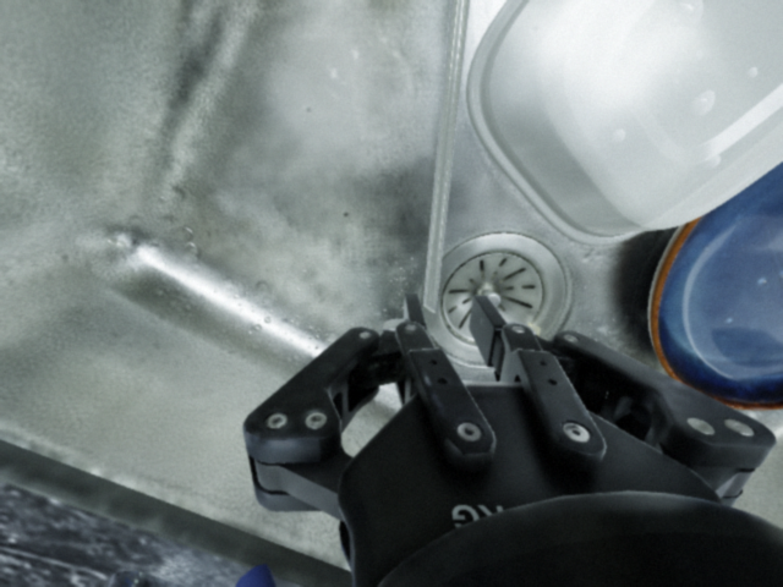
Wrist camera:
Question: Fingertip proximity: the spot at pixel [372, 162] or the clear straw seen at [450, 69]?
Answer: the spot at pixel [372, 162]

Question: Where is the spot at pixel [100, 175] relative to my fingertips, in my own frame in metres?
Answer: left 0.195 metres; up 0.069 metres; forward 0.038 metres

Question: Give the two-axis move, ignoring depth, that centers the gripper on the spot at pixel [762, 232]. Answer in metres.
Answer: right 0.217 metres; up 0.033 metres

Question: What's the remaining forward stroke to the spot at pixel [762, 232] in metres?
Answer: 0.046 metres

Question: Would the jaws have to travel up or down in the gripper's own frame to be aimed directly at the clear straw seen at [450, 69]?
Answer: up

